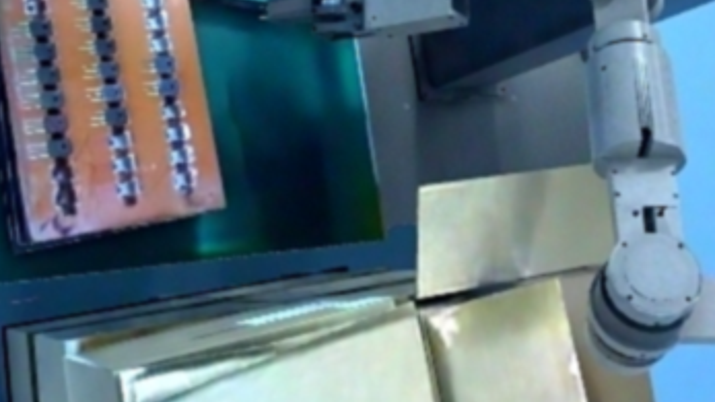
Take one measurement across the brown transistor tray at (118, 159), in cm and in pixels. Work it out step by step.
Real size: about 18.8 cm
Edge pixels: (6, 97), (199, 64)
Apparent size = sqrt((199 - 6)^2 + (97 - 64)^2) = 196 px
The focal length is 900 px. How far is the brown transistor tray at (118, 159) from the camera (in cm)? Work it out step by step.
Distance from the camera = focal length * real size / apparent size = 900 * 18.8 / 196 = 86.3 cm
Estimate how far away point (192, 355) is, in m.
0.720
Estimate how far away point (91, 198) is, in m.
0.849
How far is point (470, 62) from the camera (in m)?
1.378
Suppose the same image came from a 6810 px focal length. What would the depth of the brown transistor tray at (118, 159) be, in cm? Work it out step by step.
Distance from the camera = focal length * real size / apparent size = 6810 * 18.8 / 196 = 653.2 cm
